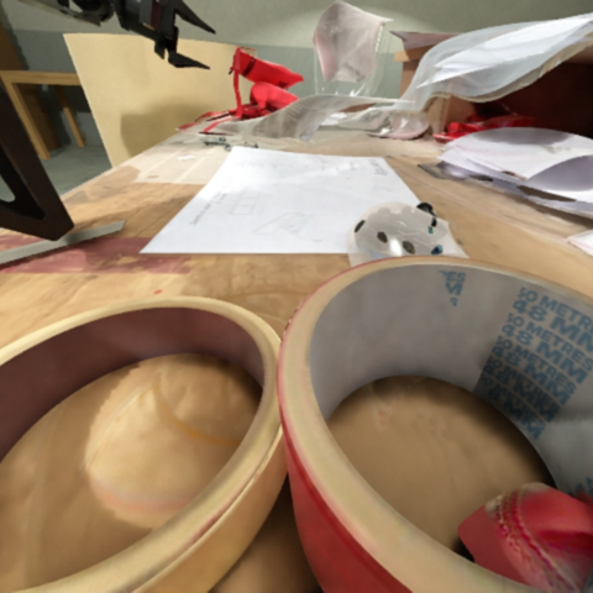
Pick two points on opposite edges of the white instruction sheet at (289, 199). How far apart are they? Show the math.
True size ≈ 21.4 cm
Edge pixels: (191, 199), (418, 199)
Size in the image = 418 - 191 = 227 px
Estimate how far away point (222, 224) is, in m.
0.24
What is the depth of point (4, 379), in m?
0.09
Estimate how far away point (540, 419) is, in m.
0.10
